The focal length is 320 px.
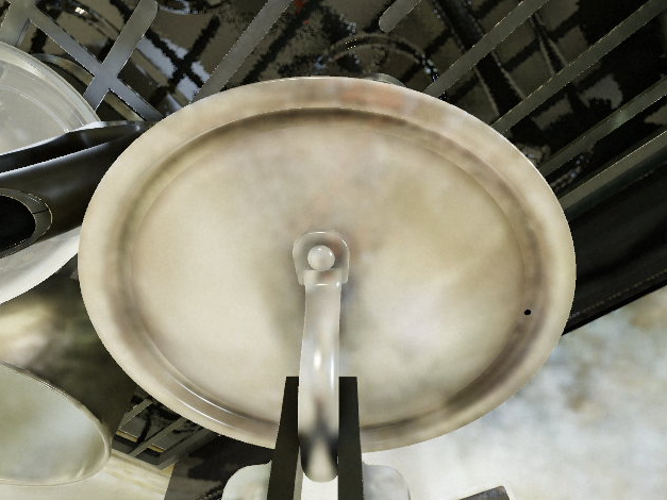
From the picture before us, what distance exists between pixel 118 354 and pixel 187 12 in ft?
0.801

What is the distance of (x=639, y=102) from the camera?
8.33 inches

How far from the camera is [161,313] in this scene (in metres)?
0.137

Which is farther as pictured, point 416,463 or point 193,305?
point 416,463

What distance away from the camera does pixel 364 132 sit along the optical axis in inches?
3.93

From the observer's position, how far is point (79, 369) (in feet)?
0.807

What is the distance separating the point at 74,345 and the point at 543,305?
0.315 meters

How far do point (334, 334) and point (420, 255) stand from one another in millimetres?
41

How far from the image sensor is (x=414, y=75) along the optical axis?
0.257 meters

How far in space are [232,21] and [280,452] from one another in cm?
28.3

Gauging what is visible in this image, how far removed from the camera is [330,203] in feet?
0.343

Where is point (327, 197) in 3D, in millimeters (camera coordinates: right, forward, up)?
(-2, 104, 17)

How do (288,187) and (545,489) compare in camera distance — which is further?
(545,489)

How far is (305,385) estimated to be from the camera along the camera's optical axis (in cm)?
9.0

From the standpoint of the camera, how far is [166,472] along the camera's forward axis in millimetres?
570

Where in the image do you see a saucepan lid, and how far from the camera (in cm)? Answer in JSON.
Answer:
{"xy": [352, 240], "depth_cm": 10.8}

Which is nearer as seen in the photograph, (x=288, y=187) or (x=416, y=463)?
(x=288, y=187)

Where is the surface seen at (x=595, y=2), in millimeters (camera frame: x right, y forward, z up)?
(177, 214, 168)
